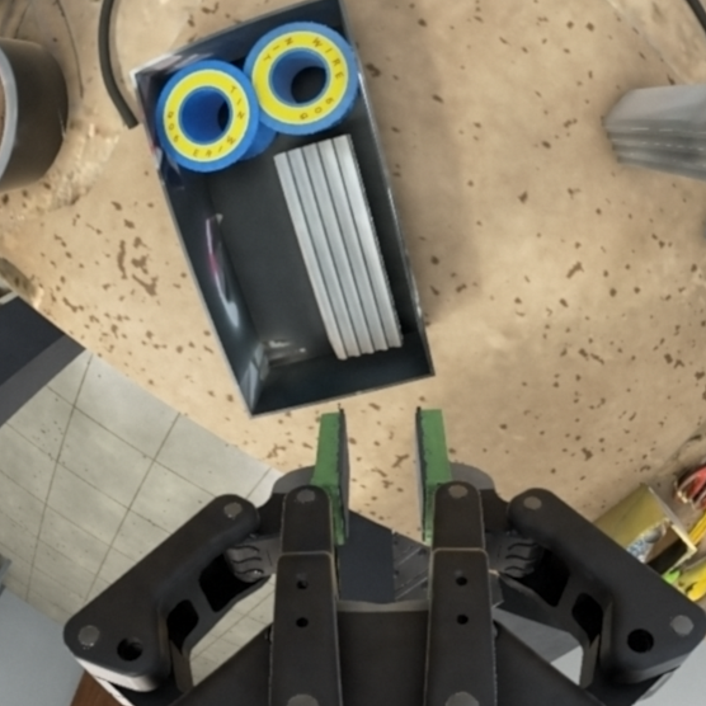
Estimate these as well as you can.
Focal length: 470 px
From the viewpoint of this photo, the blue solder spool located at (x=180, y=100) is 178 mm away.
Seen from the camera, the tape roll located at (x=42, y=83) lies at a depth of 191 mm.
The distance between the lens and the spot at pixel (x=671, y=160) is 168 mm.
The distance between the lens and the spot at pixel (x=459, y=69) is 207 mm.
The z-distance from the camera to the spot at pixel (x=353, y=140) is 225 mm.
